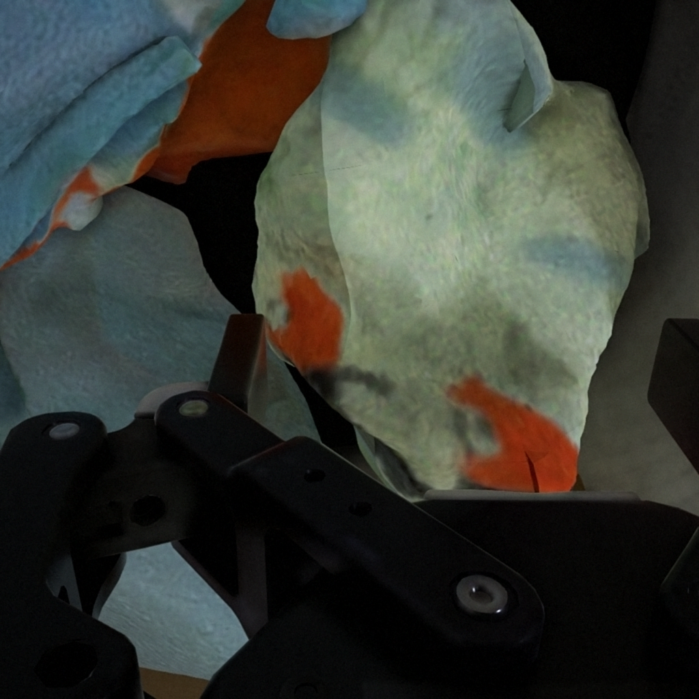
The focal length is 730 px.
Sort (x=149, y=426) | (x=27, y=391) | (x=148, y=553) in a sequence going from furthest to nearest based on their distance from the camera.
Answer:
(x=27, y=391) → (x=148, y=553) → (x=149, y=426)

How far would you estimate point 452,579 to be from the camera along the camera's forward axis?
0.077m

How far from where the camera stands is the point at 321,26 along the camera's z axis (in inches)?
5.84

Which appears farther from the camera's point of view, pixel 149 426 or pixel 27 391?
pixel 27 391

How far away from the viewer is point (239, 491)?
96 millimetres

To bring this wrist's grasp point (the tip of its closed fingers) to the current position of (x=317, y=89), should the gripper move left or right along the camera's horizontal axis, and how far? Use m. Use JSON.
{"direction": "left", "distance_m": 0.031}

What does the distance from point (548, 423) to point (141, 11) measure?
0.434 feet

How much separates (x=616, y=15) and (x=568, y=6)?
11.5cm

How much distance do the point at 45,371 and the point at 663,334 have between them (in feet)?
0.590

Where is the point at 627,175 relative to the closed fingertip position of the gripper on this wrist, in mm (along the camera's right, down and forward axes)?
(52, -43, 27)

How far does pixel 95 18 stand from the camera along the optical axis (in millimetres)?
156

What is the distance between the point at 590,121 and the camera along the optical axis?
0.196 meters

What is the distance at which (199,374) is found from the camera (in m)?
0.236

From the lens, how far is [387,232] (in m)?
0.163

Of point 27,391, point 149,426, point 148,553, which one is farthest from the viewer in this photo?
point 27,391

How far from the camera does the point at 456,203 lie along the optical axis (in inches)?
6.88

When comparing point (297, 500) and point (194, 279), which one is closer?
point (297, 500)

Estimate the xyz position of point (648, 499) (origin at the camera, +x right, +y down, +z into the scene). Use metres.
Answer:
(0.087, 0.044, 0.213)

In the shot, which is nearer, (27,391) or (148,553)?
(148,553)

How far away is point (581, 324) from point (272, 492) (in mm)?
122

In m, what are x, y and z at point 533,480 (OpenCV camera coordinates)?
(0.042, 0.030, 0.165)

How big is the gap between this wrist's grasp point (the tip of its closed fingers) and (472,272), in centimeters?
1.9

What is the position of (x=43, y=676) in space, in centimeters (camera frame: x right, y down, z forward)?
(-3.0, 3.2, 7.2)

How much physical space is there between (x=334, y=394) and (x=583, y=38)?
0.130 metres

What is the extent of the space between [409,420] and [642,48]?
22.4 cm

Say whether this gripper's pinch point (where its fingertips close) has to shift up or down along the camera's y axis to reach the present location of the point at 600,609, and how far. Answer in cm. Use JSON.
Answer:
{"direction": "down", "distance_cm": 3.4}

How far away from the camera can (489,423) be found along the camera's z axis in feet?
0.543
